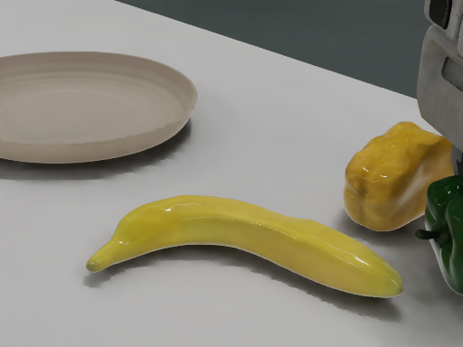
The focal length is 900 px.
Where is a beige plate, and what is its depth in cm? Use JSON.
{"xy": [51, 99], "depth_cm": 82.9}
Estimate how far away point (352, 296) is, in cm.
56.9
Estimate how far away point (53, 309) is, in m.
0.542
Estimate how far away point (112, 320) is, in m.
0.535
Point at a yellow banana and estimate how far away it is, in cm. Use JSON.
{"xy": [336, 265], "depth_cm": 55.6}
